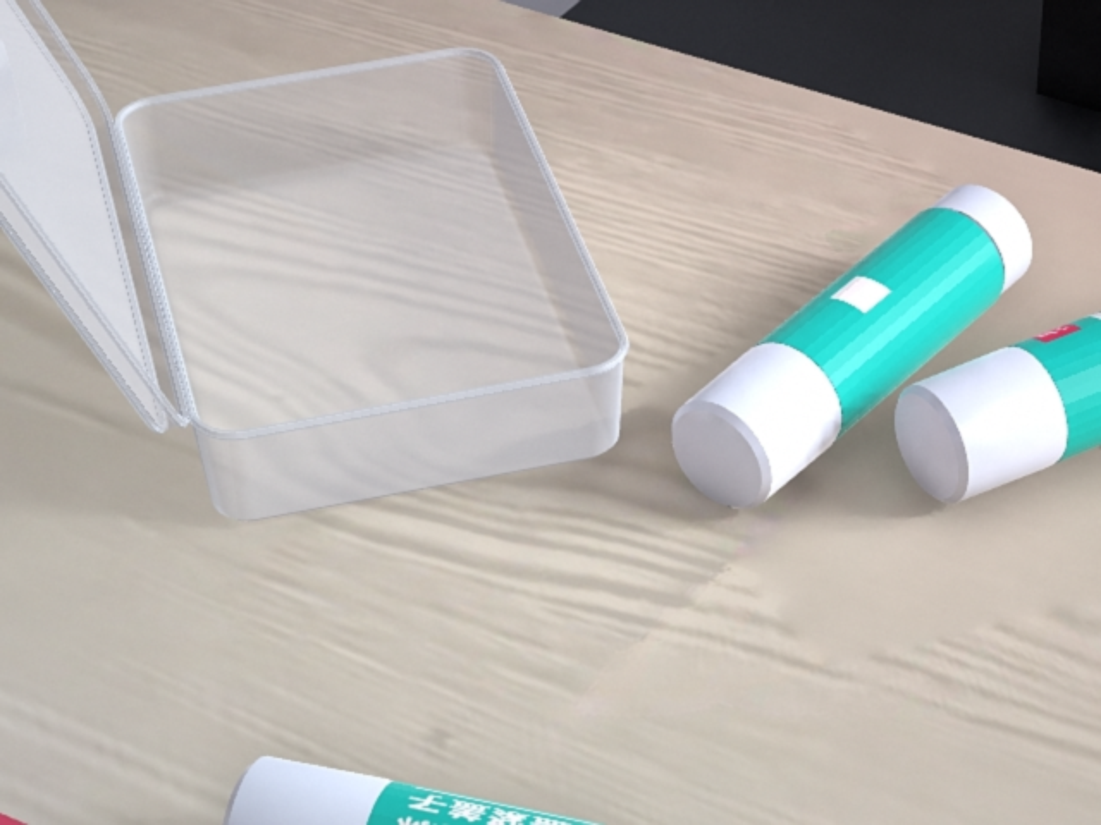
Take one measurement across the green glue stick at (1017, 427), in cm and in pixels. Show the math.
Actual size ≈ 2.5 cm
Edge pixels: (989, 353), (1035, 472)
Size in pixels = sqrt((1035 - 989)^2 + (472 - 353)^2) = 128 px
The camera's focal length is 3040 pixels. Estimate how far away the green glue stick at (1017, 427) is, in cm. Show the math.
Distance from the camera = focal length * actual size / size in pixels = 3040 * 2.5 / 128 = 59.4 cm
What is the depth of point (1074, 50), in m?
1.381
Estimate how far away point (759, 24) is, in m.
1.463
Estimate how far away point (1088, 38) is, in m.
1.373
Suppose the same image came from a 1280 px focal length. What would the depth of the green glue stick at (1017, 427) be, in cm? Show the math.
Distance from the camera = focal length * actual size / size in pixels = 1280 * 2.5 / 128 = 25.0 cm
